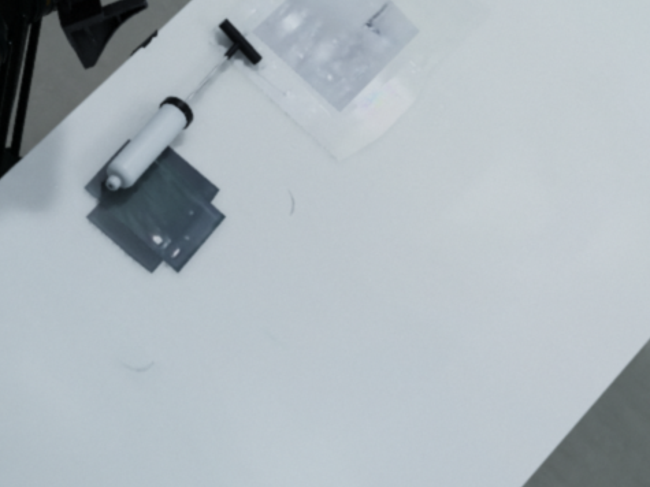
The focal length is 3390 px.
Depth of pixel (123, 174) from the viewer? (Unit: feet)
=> Around 13.2 feet
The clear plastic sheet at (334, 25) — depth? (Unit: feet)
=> Around 14.0 feet
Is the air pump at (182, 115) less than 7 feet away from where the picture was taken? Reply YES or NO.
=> NO
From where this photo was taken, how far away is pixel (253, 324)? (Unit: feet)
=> Around 13.3 feet
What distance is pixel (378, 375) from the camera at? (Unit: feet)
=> Around 13.4 feet
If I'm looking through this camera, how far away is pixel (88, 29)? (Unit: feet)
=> Around 12.6 feet
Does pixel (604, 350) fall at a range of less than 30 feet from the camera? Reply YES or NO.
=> YES
